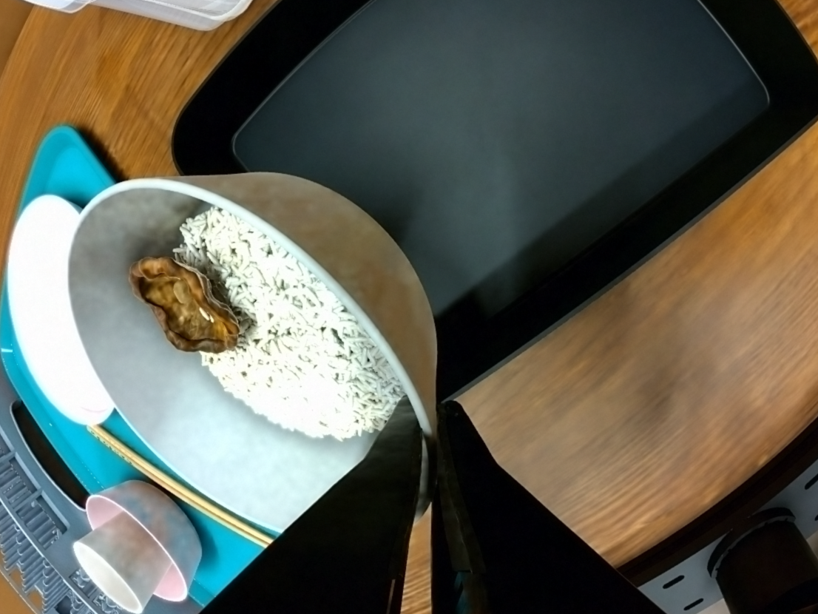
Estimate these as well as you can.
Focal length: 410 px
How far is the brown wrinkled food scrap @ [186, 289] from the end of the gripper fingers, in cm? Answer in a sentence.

Measured from the fingertips, the brown wrinkled food scrap @ [186, 289] is 8.2 centimetres away.

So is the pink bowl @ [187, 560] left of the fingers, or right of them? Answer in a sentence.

The side of the gripper that the pink bowl @ [187, 560] is on is the left.

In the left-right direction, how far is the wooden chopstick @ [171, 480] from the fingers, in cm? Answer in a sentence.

The sideways correction needed to align the end effector with the wooden chopstick @ [171, 480] is 20.7 centimetres left.

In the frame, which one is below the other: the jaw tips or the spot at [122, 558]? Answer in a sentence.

In the frame, the spot at [122, 558] is below the jaw tips.

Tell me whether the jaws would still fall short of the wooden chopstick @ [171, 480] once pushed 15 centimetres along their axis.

No

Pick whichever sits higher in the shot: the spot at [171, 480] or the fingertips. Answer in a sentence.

In the shot, the fingertips appear higher than the spot at [171, 480].

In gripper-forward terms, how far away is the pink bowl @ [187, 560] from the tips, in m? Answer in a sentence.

To be level with the pink bowl @ [187, 560], the gripper must still advance 0.039 metres.

